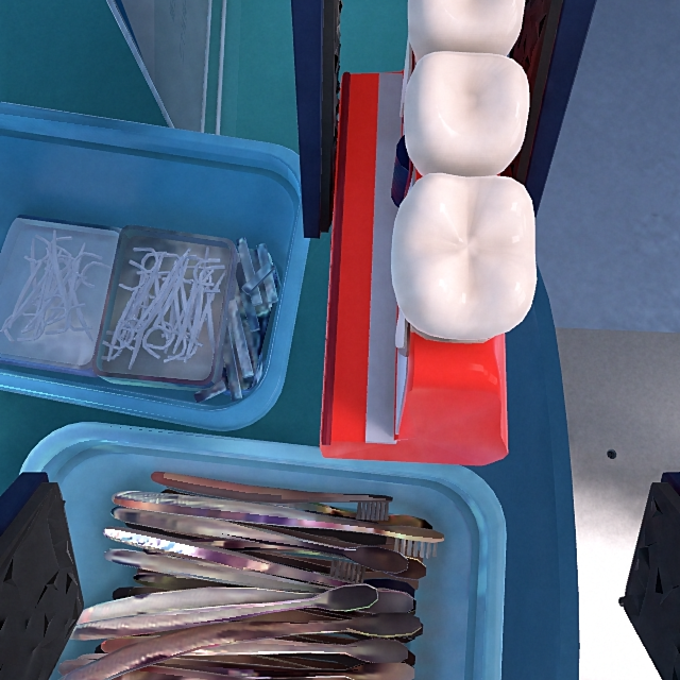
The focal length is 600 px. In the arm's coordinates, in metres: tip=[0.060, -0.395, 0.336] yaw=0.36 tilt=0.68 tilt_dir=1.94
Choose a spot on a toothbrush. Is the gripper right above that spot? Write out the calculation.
Toothbrush: pixel (113, 663)
Where the gripper would land: (345, 524)
Error right in the image ≈ -0.116 m
Error up in the image ≈ -0.066 m
Image right, in the arm's axes = (cos(yaw), sin(yaw)) = (cos(0.36), sin(0.36)) = (0.936, 0.352)
Image up, in the arm's axes = (-sin(yaw), cos(yaw)) = (-0.352, 0.936)
Move = error right × image right + error up × image up = -0.116 × (0.936, 0.352) + (-0.066) × (-0.352, 0.936) = (-0.085, -0.103) m
Target = tip + move = (0.060, -0.395) + (-0.085, -0.103) = (-0.025, -0.498) m
Distance to move = √((-0.085)² + (-0.103)²) = 0.134 m
Lined up (within 0.02 m)? 0.134 ≥ 0.02, so no
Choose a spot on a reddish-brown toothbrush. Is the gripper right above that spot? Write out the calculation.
Reddish-brown toothbrush: pixel (187, 485)
Where the gripper would land: (345, 524)
Error right in the image ≈ -0.088 m
Error up in the image ≈ 0.020 m
Image right, in the arm's axes = (cos(yaw), sin(yaw)) = (cos(0.36), sin(0.36)) = (0.936, 0.352)
Image up, in the arm's axes = (-sin(yaw), cos(yaw)) = (-0.352, 0.936)
Move = error right × image right + error up × image up = -0.088 × (0.936, 0.352) + 0.020 × (-0.352, 0.936) = (-0.089, -0.012) m
Target = tip + move = (0.060, -0.395) + (-0.089, -0.012) = (-0.029, -0.407) m
Distance to move = √((-0.089)² + (-0.012)²) = 0.090 m
Lined up (within 0.02 m)? 0.090 ≥ 0.02, so no
